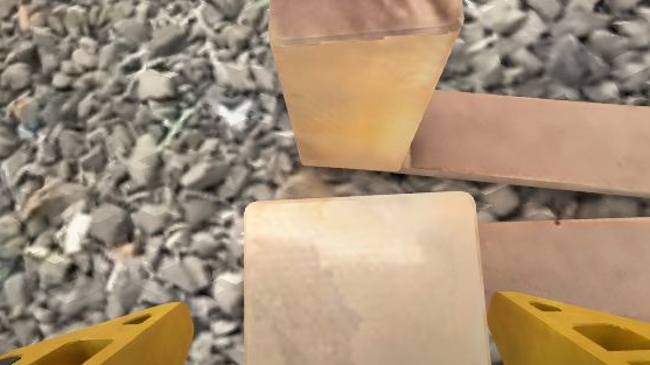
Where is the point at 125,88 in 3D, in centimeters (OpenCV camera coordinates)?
(-14.8, -7.0, 22.1)

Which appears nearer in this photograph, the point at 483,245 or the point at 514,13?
the point at 483,245

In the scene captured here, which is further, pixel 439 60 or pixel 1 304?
pixel 1 304

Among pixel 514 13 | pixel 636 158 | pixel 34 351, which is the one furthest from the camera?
pixel 514 13

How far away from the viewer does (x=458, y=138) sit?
162mm

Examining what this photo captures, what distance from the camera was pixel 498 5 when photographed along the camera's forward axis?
187 mm

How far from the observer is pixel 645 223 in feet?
0.47

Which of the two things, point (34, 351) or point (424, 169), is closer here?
point (34, 351)

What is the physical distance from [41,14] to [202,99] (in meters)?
0.17

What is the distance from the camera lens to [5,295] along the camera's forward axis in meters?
0.20

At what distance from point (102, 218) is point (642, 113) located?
0.33 meters

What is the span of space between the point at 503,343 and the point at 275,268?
7.0 centimetres

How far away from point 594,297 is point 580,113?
0.10 meters

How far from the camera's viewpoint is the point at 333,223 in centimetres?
6.8

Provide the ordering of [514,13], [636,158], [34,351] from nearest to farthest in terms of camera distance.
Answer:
[34,351] < [636,158] < [514,13]

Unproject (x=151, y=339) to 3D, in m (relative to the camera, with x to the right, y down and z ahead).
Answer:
(-0.044, 0.040, 0.074)

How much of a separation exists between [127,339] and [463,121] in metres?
0.17

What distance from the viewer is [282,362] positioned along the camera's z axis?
6.6 centimetres

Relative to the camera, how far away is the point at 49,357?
63mm

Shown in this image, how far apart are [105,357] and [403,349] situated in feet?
0.21

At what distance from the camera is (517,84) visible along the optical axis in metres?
0.18

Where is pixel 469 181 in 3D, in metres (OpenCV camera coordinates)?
(0.087, -0.001, 0.173)

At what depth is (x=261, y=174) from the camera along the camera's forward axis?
0.631ft
